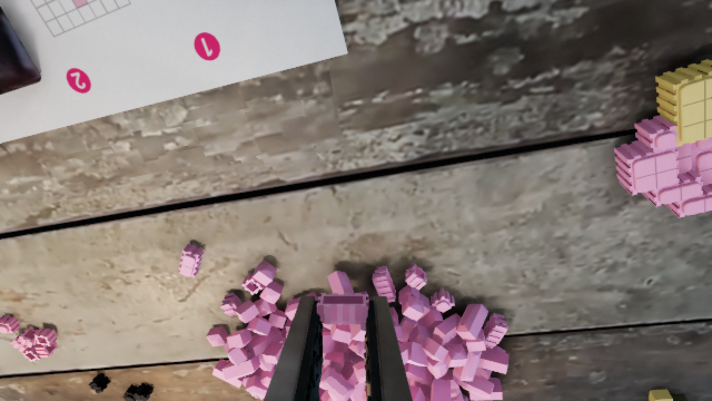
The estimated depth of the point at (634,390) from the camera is 21.0 cm.
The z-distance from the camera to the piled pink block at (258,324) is 19.2 cm.
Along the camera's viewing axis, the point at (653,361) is 19.9 cm out.
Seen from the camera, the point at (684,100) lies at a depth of 12.7 cm.
